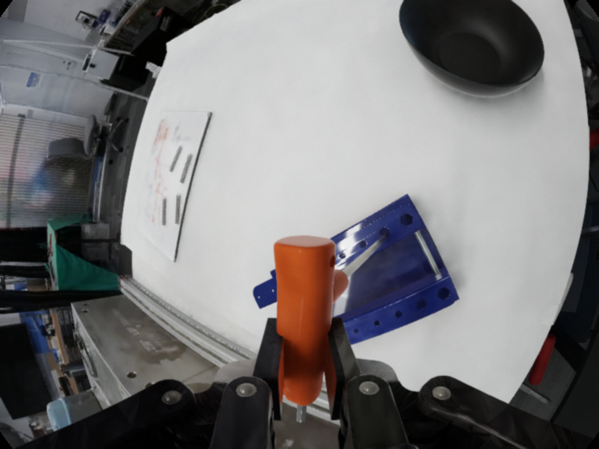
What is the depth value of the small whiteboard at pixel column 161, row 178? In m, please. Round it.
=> 0.49 m
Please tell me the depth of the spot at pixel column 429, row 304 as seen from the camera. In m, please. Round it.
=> 0.18 m
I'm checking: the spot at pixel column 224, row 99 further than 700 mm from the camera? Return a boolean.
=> false
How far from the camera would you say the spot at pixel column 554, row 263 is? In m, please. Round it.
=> 0.17 m
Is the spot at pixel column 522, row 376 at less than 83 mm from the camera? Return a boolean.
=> false
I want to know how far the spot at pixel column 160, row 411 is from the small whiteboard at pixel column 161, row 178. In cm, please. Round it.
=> 54 cm
